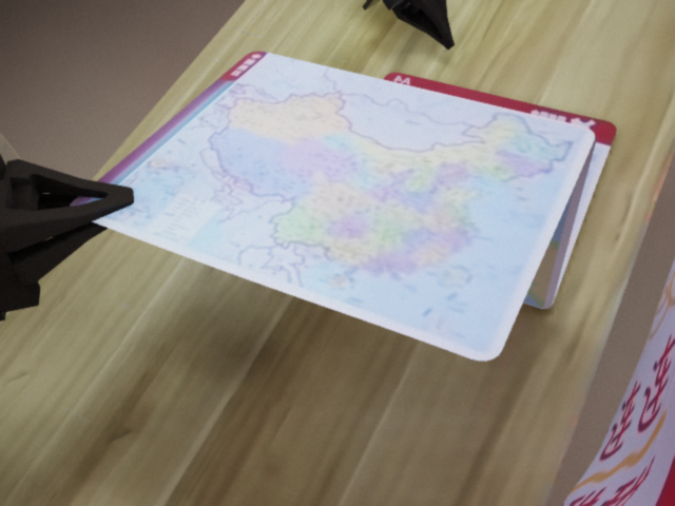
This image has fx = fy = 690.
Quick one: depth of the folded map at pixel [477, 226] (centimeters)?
approx. 40.7 cm
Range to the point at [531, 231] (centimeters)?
approx. 40.2 cm
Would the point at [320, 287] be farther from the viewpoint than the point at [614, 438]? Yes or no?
no
